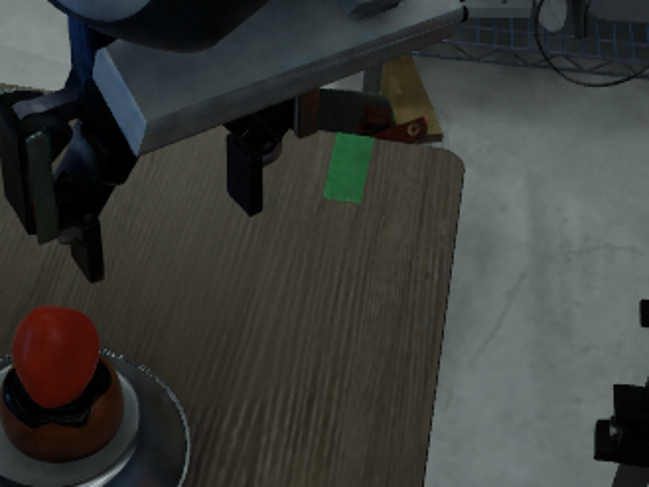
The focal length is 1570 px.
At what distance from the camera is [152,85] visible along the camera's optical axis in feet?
1.735

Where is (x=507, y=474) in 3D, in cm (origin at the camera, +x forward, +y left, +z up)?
(168.9, -19.1, -24.1)

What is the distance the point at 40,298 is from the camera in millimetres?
870

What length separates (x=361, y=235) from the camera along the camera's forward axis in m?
0.921

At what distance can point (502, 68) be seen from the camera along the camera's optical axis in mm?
2168

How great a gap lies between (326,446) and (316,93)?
208 millimetres

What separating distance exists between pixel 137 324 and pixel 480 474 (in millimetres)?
888

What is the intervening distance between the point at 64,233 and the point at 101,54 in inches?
6.07

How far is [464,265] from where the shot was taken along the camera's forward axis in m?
1.899

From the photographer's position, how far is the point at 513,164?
2.030 meters

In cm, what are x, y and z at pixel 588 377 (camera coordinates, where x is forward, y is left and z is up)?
(178.9, -29.3, -14.8)

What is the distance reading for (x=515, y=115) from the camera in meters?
2.099

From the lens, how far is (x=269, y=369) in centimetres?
84.5

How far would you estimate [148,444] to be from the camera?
781mm

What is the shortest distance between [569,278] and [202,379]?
111.5cm

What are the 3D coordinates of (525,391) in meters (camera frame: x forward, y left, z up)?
(1.769, -0.220, -0.162)
